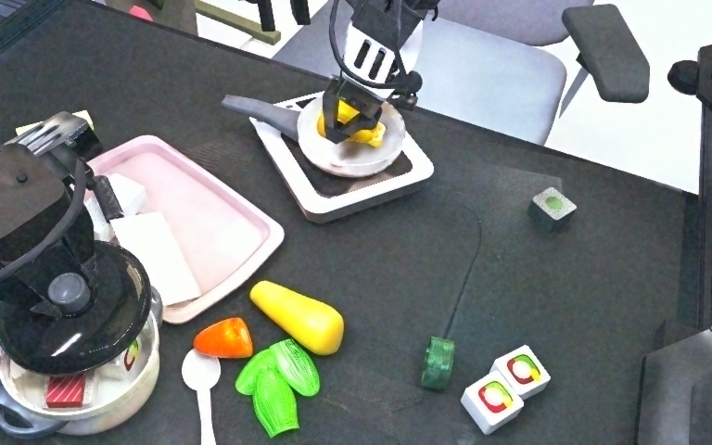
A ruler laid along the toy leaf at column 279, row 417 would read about six centimetres.
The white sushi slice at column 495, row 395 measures four centimetres across.
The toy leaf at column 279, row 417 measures three centimetres across.
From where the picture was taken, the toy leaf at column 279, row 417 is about fifty-four centimetres away.
